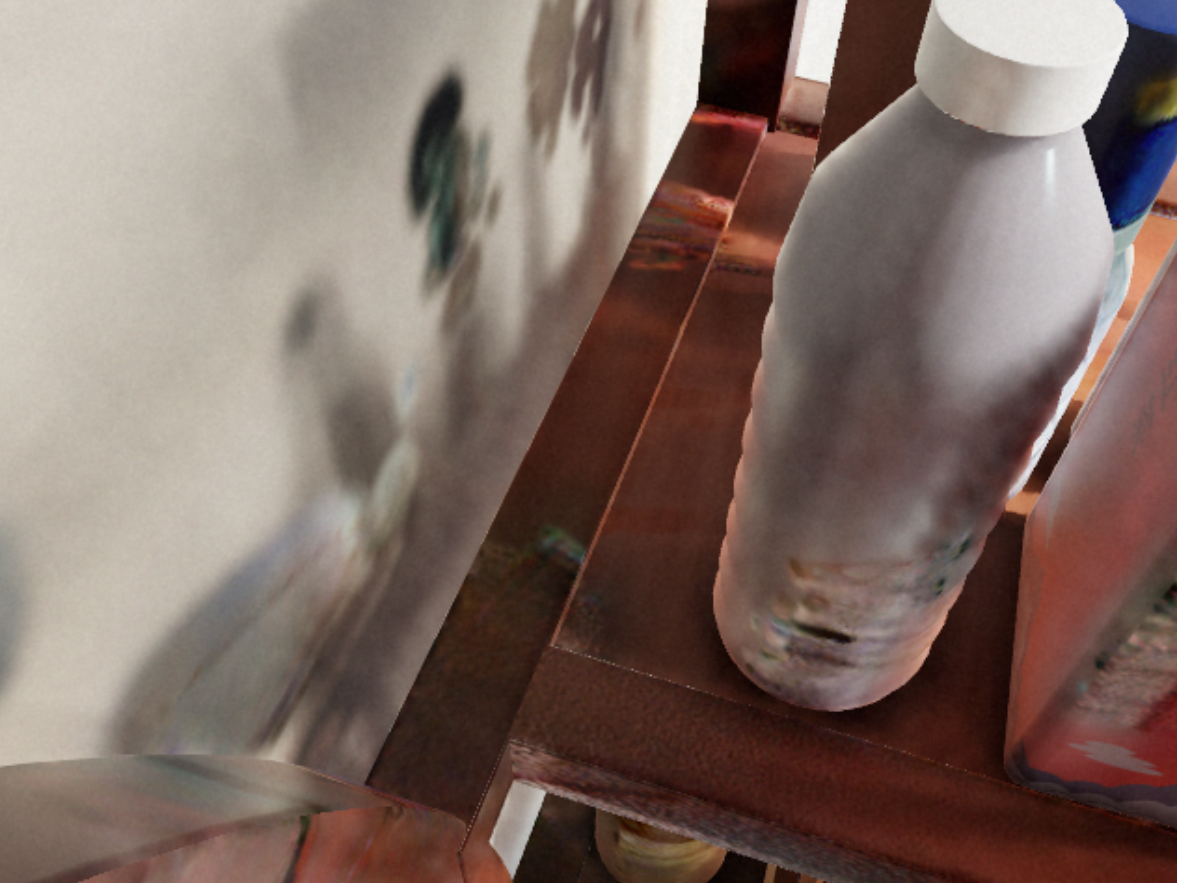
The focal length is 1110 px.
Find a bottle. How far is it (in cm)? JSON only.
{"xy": [937, 315], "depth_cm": 18.1}
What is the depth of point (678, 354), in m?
0.370
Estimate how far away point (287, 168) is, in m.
0.223
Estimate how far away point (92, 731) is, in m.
0.214
